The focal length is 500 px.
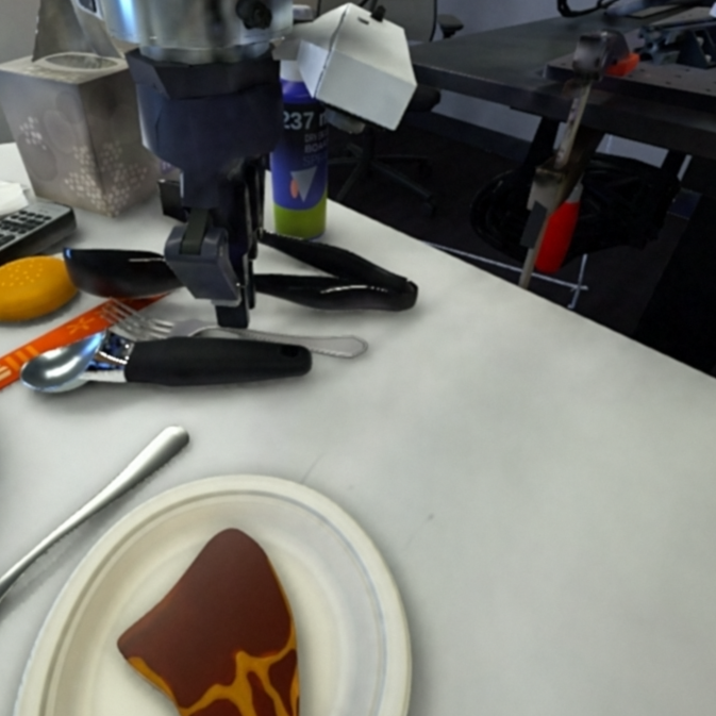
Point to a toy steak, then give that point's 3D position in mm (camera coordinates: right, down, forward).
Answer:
(242, 627), at (-48, 108, 224)

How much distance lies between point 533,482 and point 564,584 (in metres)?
0.053

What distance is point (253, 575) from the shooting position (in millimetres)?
239

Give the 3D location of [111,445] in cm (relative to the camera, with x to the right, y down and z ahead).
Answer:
(-14.4, 4.8, 29.6)

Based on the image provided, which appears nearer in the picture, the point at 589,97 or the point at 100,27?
the point at 589,97

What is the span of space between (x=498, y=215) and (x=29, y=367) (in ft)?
1.542

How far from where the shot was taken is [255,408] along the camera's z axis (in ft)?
1.052

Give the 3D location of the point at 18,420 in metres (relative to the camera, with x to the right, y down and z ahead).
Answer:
(-0.206, 0.036, 0.304)

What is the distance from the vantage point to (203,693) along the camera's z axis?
208 mm

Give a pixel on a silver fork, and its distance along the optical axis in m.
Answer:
(317, 343), 0.361 m

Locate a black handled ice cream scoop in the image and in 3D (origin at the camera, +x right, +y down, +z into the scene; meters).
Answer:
(133,356), at (-0.141, -0.003, 0.311)

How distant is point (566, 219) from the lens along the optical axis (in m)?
0.440

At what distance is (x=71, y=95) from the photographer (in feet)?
1.280

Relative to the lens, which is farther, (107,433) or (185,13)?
(107,433)

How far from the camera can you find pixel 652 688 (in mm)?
233

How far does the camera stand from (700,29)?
37.0cm

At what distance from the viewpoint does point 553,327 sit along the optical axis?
0.391 metres

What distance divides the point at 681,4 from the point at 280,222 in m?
0.780

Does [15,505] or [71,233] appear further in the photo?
[71,233]

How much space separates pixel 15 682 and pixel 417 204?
2066mm
